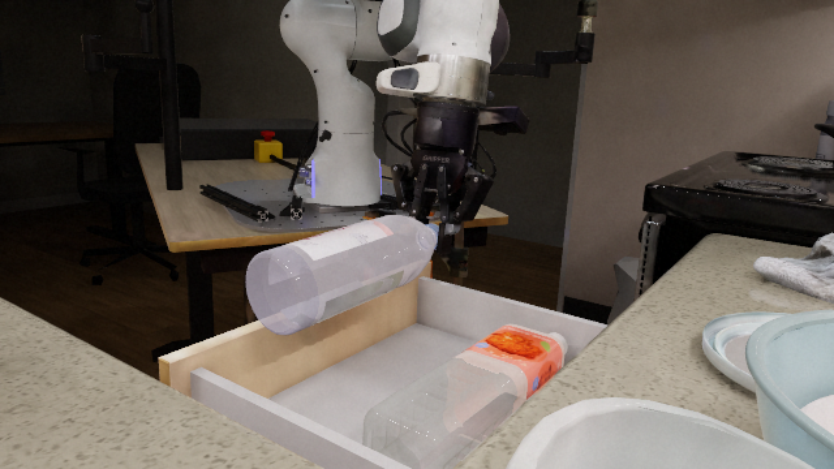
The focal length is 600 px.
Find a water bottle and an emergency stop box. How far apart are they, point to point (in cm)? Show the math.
Water bottle: at (342, 267), depth ≈ 57.2 cm
Emergency stop box: at (262, 153), depth ≈ 175.7 cm
Offset across the image ≈ 46.3 cm
Depth offset = 175.7 - 57.2 = 118.5 cm
Total distance = √(offset across the image² + depth offset²) = √(46.3² + 118.5²) = 127.2 cm
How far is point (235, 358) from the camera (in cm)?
59.5
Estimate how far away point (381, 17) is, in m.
0.766
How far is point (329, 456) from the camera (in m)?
0.461
